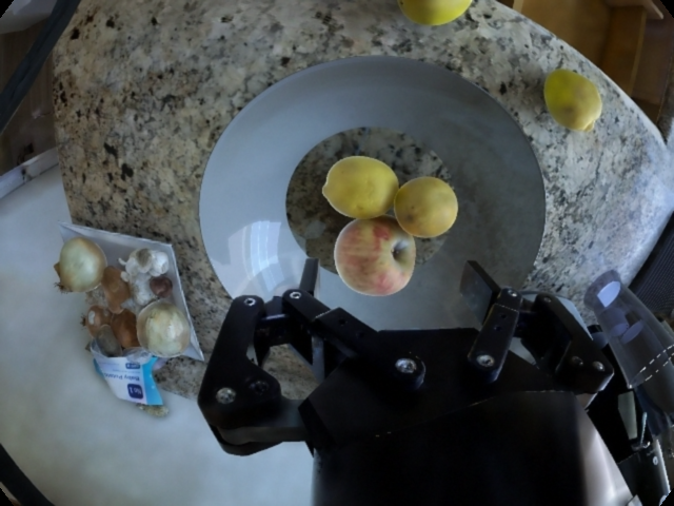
Q: I want to know how far the clear container seen at x=630, y=341 is from the camera.
A: Roughly 23 cm from the viewpoint.
Q: Which has more distance from the camera: the spot at x=435, y=27 or the yellow onion seen at x=79, y=264?
A: The yellow onion seen at x=79, y=264 sits farther back.
Q: the depth at the yellow lemon seen at x=572, y=112?
A: Somewhere near 17 cm.
